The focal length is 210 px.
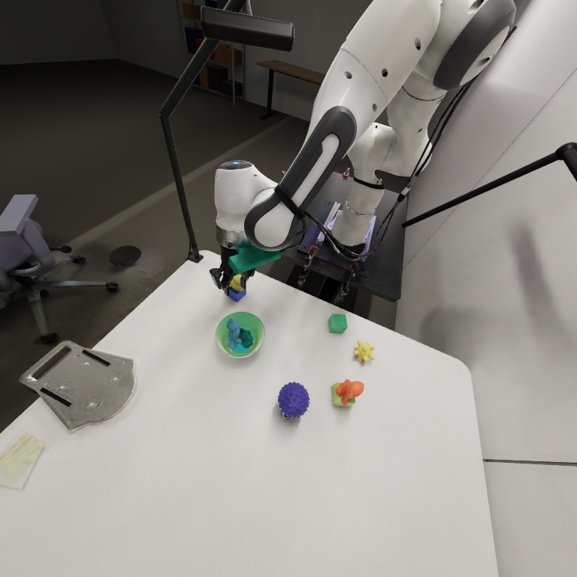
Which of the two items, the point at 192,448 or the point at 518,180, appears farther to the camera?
the point at 518,180

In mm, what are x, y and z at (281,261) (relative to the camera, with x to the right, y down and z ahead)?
(-62, -232, 1843)

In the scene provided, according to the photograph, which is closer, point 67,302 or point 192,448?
point 192,448

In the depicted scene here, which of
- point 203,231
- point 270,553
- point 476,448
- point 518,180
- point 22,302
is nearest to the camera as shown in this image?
point 270,553

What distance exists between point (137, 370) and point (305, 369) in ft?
1.688

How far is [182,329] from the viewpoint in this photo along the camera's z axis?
726mm

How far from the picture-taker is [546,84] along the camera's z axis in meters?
1.103

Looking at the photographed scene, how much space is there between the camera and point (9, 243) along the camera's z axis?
3.343 feet

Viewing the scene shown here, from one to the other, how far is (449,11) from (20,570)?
1.182 metres

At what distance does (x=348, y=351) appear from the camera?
0.775m

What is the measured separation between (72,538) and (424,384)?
986mm

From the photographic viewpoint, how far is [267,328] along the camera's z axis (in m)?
0.779

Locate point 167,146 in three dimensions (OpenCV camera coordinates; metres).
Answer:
(-0.330, -0.389, 0.580)

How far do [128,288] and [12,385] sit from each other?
68.3 centimetres

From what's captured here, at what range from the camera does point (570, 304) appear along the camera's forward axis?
1.938ft

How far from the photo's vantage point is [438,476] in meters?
0.594

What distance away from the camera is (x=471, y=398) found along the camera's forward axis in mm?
744
